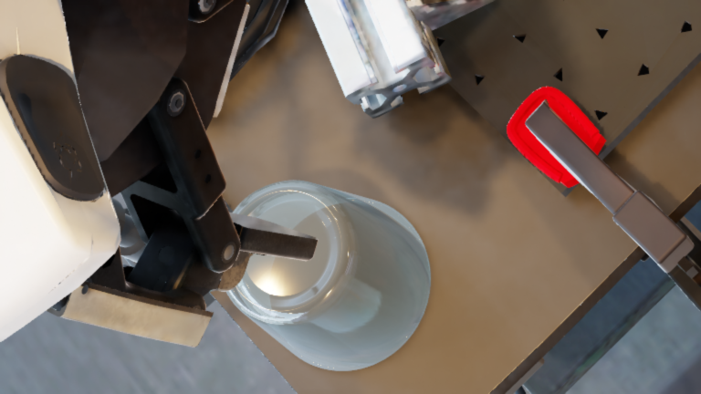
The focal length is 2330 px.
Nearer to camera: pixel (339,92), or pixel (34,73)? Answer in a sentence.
The nearer to the camera, of pixel (339,92) and pixel (34,73), is pixel (34,73).
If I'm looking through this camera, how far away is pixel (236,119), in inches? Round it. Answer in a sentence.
The camera depth at pixel (236,119) is 41 inches.
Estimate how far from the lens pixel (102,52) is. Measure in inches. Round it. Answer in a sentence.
Measured from the camera, pixel (102,52) is 20 inches away.
